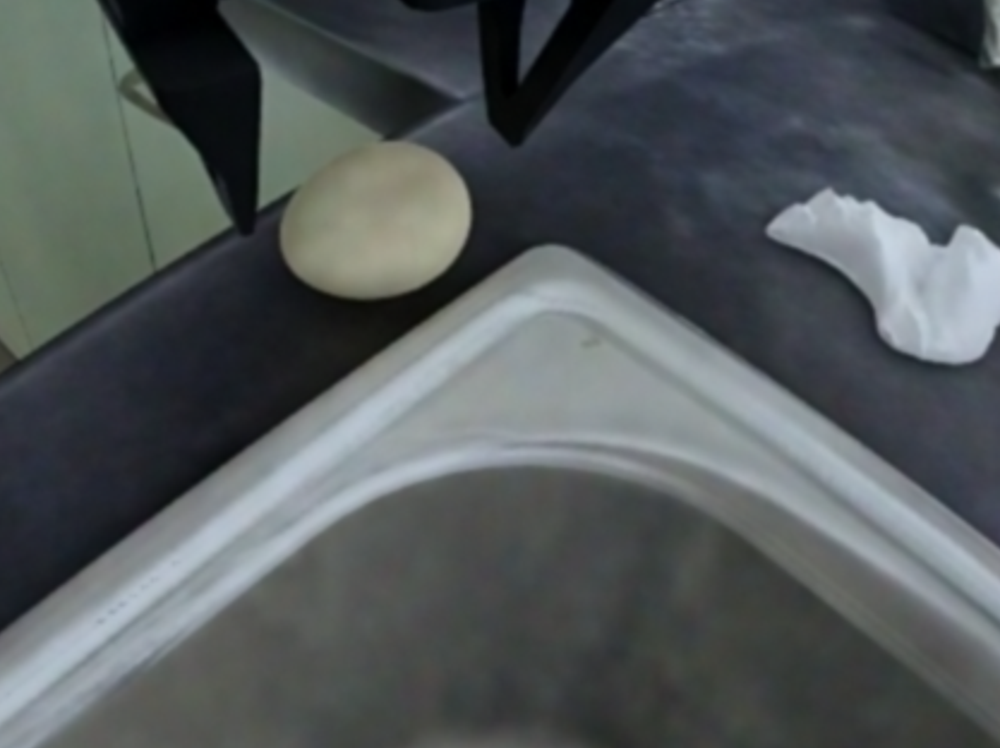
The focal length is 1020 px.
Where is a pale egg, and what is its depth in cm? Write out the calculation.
Pixel: (344, 219)
Edges: (283, 220), (470, 220)
Span in the image = 470 - 283 = 187 px
Actual span ≈ 5.1 cm
Depth = focal length * actual span / span in the image = 1020 * 5.1 / 187 = 27.8 cm
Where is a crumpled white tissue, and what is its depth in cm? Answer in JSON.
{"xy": [965, 300], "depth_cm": 27.5}
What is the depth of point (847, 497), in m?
0.253
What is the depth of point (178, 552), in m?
0.236
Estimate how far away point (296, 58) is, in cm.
40.8
